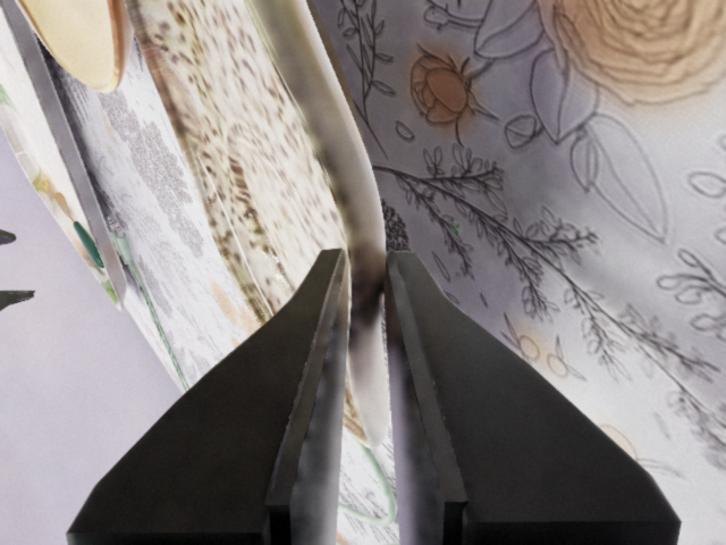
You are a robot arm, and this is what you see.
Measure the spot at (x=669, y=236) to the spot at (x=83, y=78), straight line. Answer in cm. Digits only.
26.3
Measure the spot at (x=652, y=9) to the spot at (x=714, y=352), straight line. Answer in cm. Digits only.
6.2
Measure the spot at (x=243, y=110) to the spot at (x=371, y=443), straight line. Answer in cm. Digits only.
9.0
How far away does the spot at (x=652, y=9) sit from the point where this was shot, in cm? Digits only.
10.4
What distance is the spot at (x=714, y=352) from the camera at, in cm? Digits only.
12.5
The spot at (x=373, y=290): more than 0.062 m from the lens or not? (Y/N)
Y
